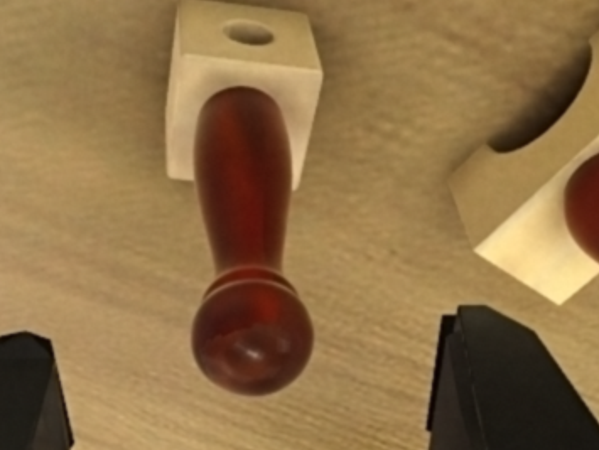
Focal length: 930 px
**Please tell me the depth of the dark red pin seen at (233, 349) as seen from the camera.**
approx. 5.2 inches

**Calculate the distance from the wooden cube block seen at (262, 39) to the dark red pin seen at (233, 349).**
approx. 3.5 inches

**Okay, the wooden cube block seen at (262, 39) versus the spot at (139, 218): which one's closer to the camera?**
the wooden cube block seen at (262, 39)

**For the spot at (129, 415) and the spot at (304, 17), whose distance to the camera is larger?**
the spot at (129, 415)

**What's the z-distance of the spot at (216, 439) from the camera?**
approx. 11.5 inches

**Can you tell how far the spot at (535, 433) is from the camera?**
approx. 4.2 inches

